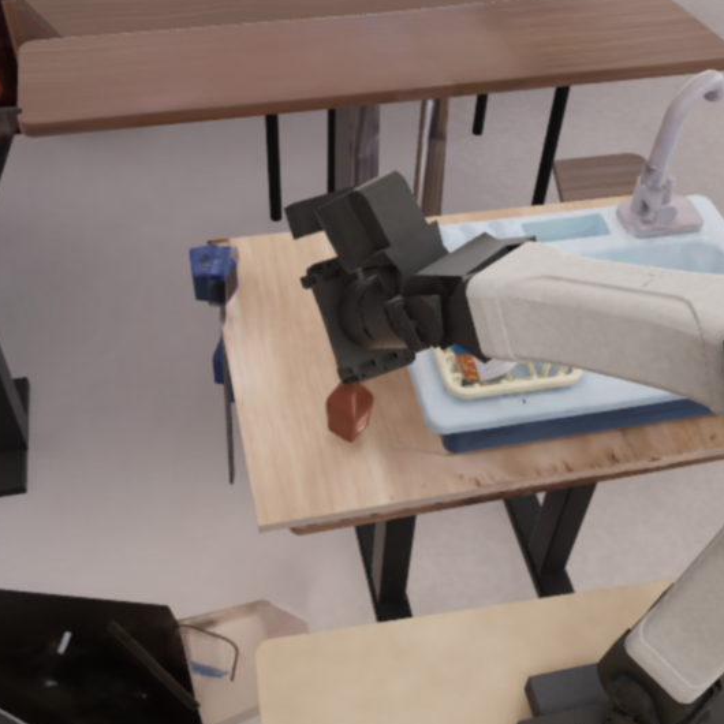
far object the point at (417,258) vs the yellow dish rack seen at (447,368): yellow dish rack seen at (447,368)
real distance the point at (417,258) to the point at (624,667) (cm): 31
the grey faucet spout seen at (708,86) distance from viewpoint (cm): 93
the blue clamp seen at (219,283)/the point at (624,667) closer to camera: point at (624,667)
